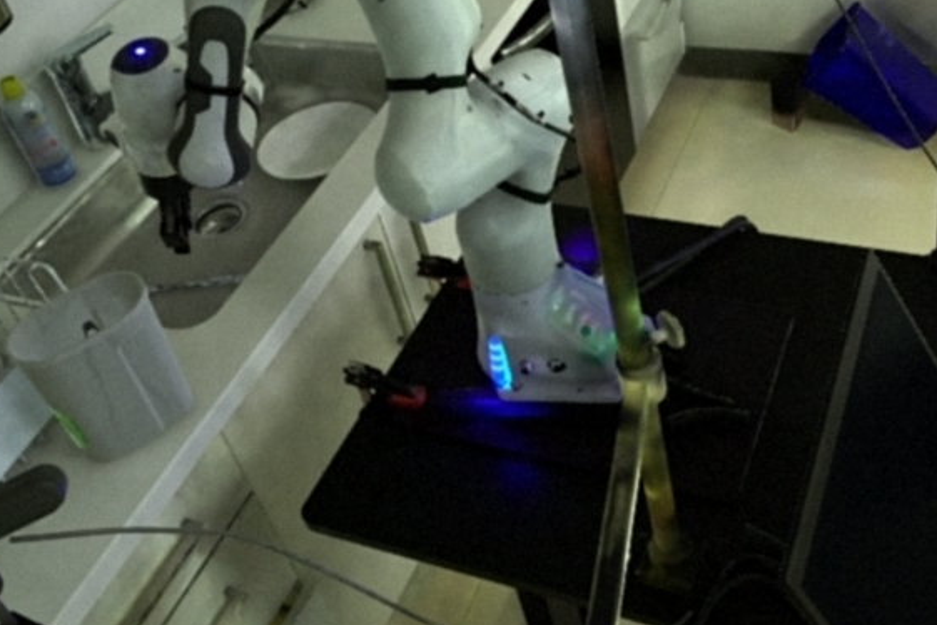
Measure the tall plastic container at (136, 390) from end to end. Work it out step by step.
Actual size ≈ 21.6 cm
Opposite edges: (61, 294), (146, 442)
Size in the image = √((146 - 61)² + (442 - 294)²) = 171 px
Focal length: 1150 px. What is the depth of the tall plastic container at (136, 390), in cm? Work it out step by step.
Depth = focal length · actual size / size in the image = 1150 · 21.6 / 171 = 145.3 cm
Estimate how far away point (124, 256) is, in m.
1.986
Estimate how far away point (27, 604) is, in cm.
130.2
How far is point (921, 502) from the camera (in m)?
1.076
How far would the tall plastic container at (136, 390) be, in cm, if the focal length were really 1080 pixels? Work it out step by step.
Depth = focal length · actual size / size in the image = 1080 · 21.6 / 171 = 136.4 cm
